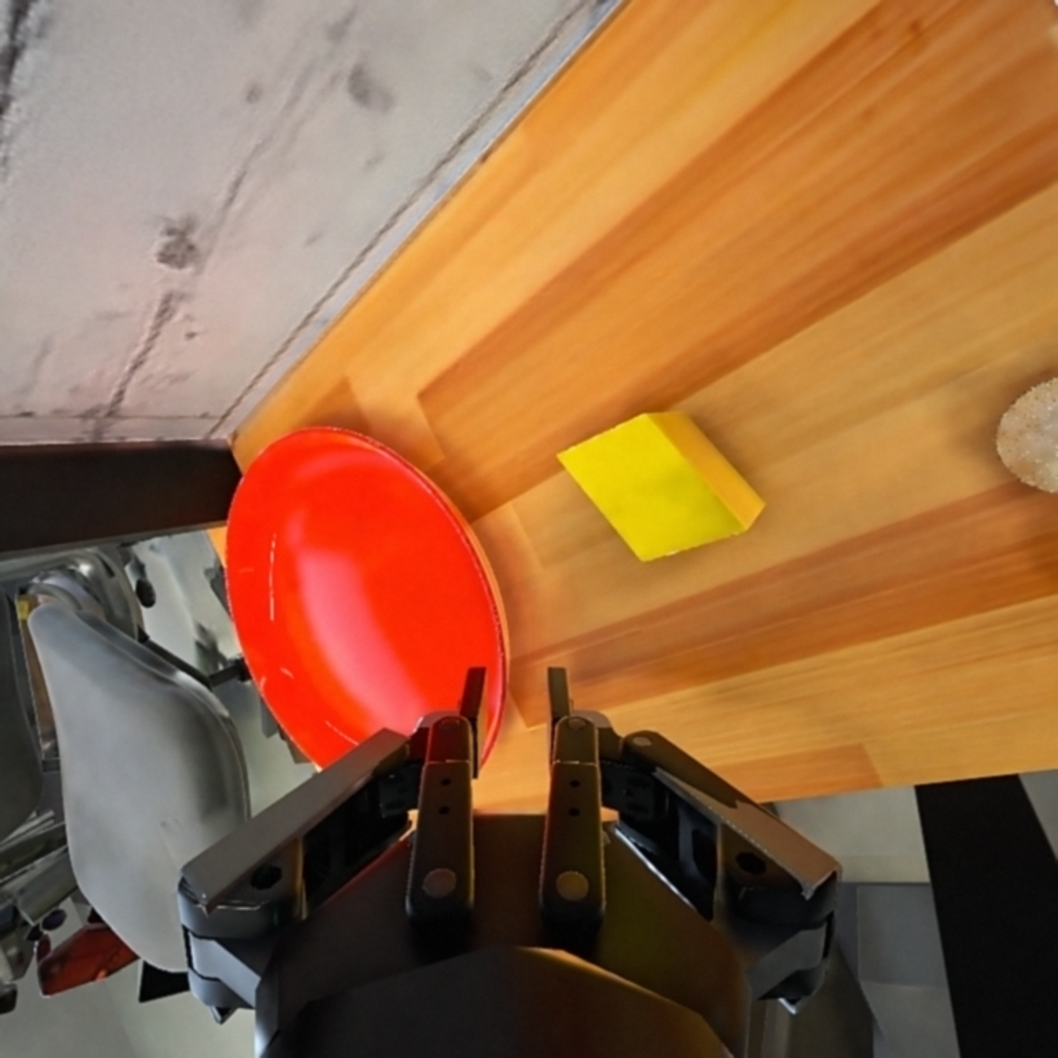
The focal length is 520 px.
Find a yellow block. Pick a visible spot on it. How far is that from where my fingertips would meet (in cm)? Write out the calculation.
Where the fingertips would meet: at (517, 690), depth: about 19.8 cm
Yellow block: at (692, 499), depth: about 13.2 cm
Ahead = object depth - fingertip depth = 13.2 - 19.8 = -6.6 cm
Right of the fingertips: about 4.6 cm
Down from the fingertips: about -6.9 cm
Straight-line distance = sqrt(ahead^2 + right^2 + down^2) = sqrt((-6.6)^2 + 4.6^2 + (-6.9)^2) = 10.6 cm
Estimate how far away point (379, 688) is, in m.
0.267
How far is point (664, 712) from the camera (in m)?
0.193
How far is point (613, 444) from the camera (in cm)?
14.0
